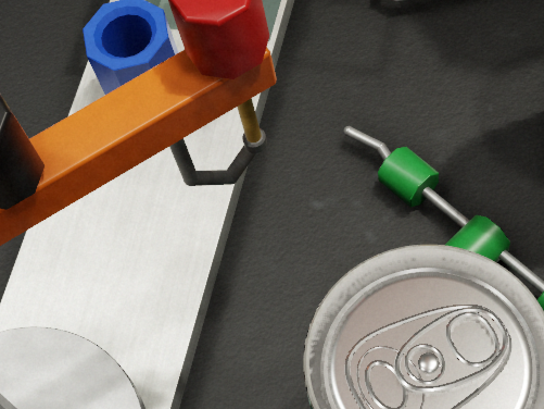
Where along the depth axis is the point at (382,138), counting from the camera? 41.1 cm
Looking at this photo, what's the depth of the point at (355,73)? 42.5 cm
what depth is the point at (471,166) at 40.2 cm
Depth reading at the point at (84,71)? 44.2 cm
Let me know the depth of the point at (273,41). 42.1 cm
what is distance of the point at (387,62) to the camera 42.6 cm
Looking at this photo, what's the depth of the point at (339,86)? 42.4 cm
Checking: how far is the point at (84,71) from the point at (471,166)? 15.2 cm
